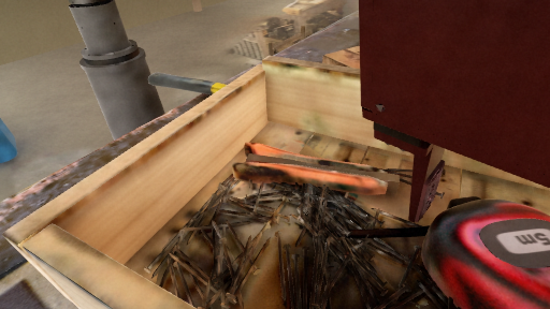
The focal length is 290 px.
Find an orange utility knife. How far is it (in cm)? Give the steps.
Location: (276, 163)
Opposite edges: (246, 162), (399, 181)
Size in the image = sqrt((399 - 246)**2 + (181 - 162)**2) = 154 px
True size ~ 12.7 cm
Depth = focal length * true size / size in the image = 290 * 12.7 / 154 = 23.9 cm
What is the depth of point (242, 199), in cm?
24.5
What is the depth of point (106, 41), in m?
0.711
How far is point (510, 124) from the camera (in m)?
0.094
